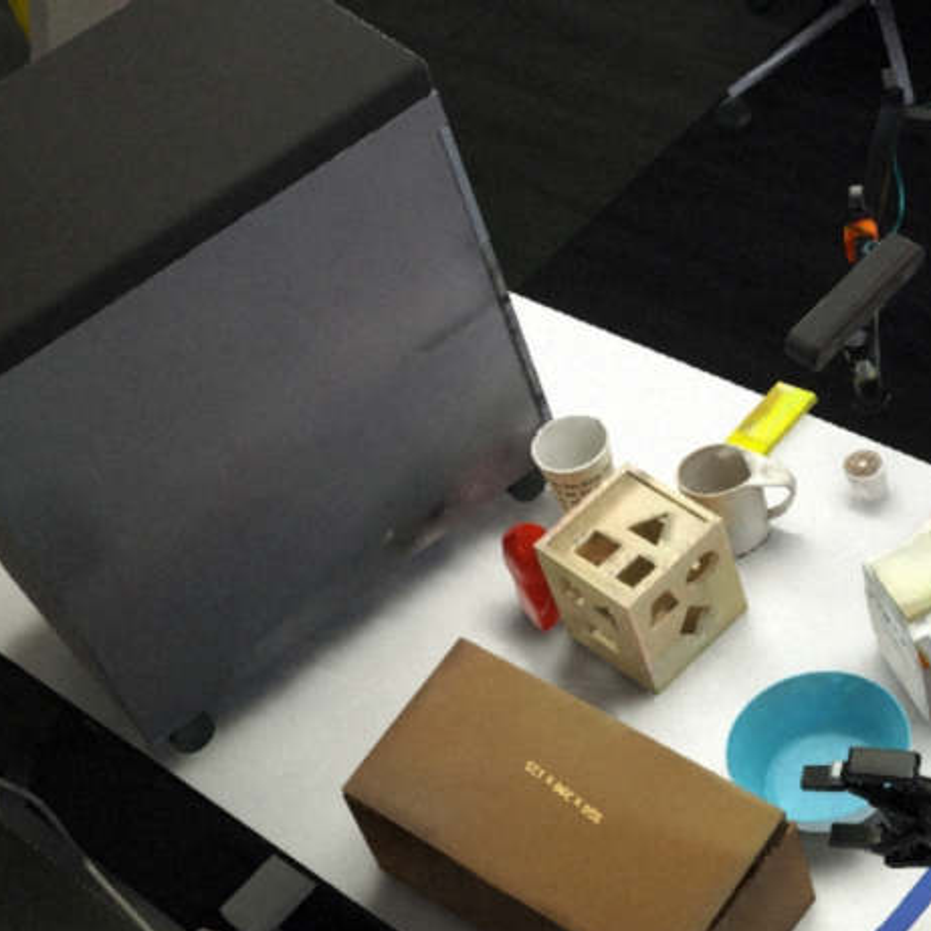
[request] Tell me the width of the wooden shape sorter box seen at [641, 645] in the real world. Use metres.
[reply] Around 0.20 metres across.
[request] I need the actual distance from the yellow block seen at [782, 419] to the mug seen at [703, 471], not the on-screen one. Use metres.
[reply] Around 0.16 metres, point to point.
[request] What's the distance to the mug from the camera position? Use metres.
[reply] Approximately 2.28 metres.
